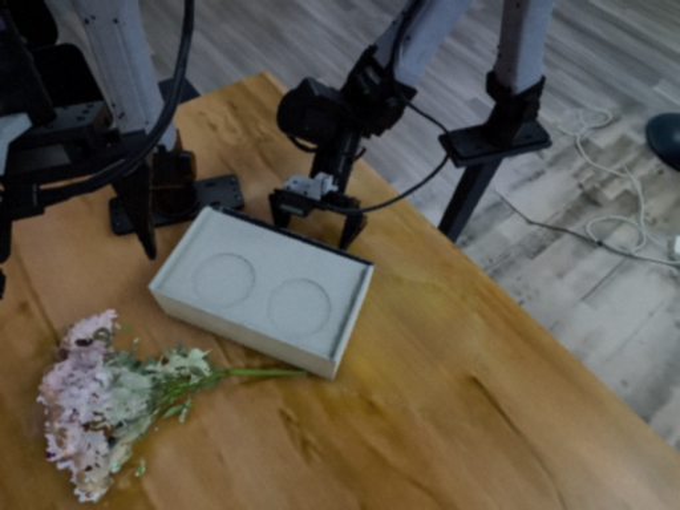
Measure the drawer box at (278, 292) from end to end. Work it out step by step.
Physical span ≈ 24.8 cm
Edge pixels: (172, 252), (354, 321)
Span in pixels = √((354 - 172)² + (321 - 252)²) = 195 px
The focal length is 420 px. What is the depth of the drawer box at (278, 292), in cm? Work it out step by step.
Distance = focal length · physical span / span in pixels = 420 · 24.8 / 195 = 53.4 cm
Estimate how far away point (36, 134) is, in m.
0.209
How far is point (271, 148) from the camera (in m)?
0.752
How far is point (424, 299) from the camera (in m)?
0.615
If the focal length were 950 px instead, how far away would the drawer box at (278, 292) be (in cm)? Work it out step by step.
Distance = focal length · physical span / span in pixels = 950 · 24.8 / 195 = 120.8 cm
